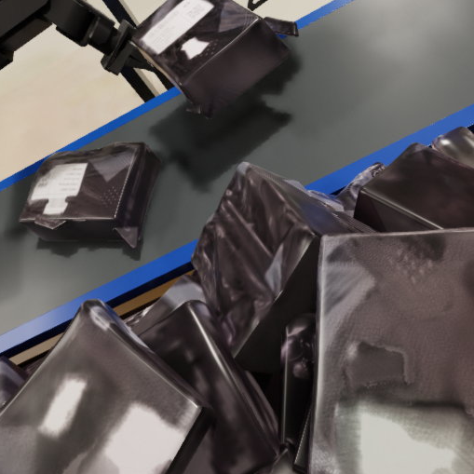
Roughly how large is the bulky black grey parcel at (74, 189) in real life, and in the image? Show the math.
Real size: about 31.9 cm
Edges: (30, 185), (150, 196)
Apparent size = sqrt((150 - 30)^2 + (196 - 185)^2) = 121 px
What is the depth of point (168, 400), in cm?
48.7
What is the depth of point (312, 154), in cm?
101.5
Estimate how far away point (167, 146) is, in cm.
118.5
